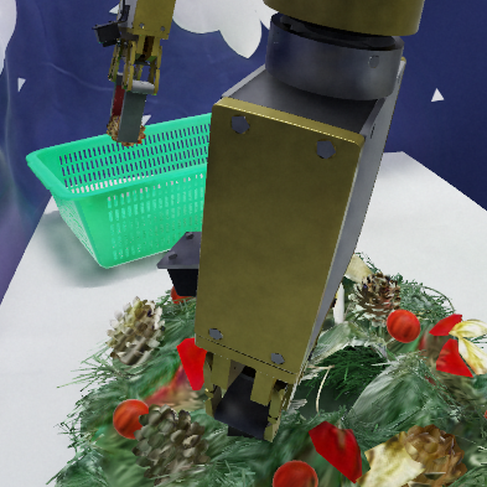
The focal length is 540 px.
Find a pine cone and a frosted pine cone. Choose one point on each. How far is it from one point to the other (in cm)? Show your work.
Pine cone: pixel (161, 443), depth ~ 26.5 cm
Frosted pine cone: pixel (134, 326), depth ~ 34.4 cm
Gap in the image plane ~ 5.6 cm
Depth gap = 34.4 - 26.5 = 7.9 cm
Distance = sqrt(gap in the image plane**2 + depth gap**2) = sqrt(5.6**2 + 7.9**2) = 9.7 cm
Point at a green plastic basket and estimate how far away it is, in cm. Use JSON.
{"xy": [89, 207], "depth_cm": 55.5}
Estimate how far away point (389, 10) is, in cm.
12.8
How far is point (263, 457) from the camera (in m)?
0.266
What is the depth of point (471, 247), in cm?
59.8
